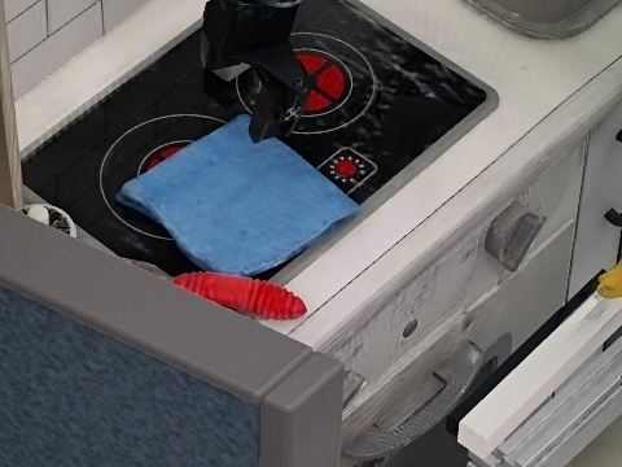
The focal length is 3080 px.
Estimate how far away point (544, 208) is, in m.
2.061
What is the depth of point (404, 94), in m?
2.013
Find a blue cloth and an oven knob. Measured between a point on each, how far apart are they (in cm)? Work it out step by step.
Blue cloth: pixel (205, 187), depth ≈ 195.0 cm
Oven knob: pixel (508, 227), depth ≈ 200.1 cm
Difference in the image plane ≈ 19.9 cm
Depth difference = 200.1 − 195.0 = 5.1 cm
Straight-line distance = √(difference in the image plane² + depth difference²) = √(19.9² + 5.1²) = 20.5 cm
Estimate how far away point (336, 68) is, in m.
2.028
